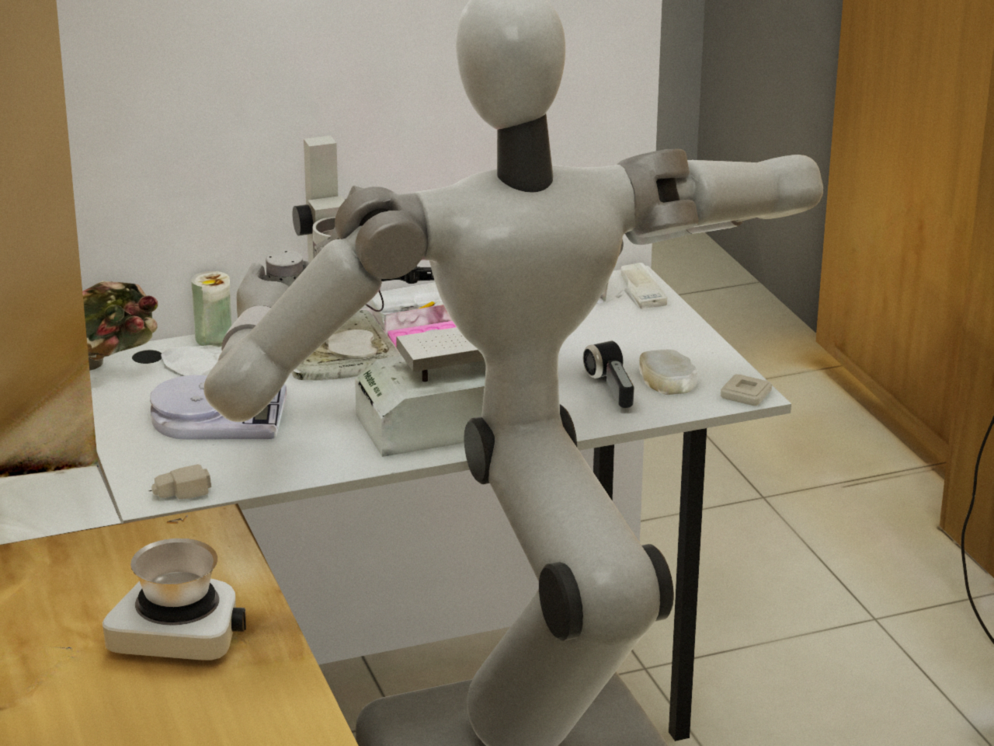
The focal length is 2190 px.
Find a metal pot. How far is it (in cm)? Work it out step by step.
Position in the image: (165, 576)
Edge pixels: (133, 572), (212, 572)
Size in the image = 212 - 133 = 79 px
Real size ≈ 10.7 cm
Depth = focal length * real size / size in the image = 2190 * 10.7 / 79 = 296.6 cm
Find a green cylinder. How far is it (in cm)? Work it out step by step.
Position in the image: (206, 316)
Edge pixels: (209, 271), (213, 344)
Size in the image = sqrt((213 - 209)^2 + (344 - 271)^2) = 73 px
Real size ≈ 12.9 cm
Depth = focal length * real size / size in the image = 2190 * 12.9 / 73 = 387.0 cm
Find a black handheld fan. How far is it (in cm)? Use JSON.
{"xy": [611, 360], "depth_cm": 372.1}
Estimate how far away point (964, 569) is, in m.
4.498
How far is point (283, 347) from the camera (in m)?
3.155
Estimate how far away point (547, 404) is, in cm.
332.3
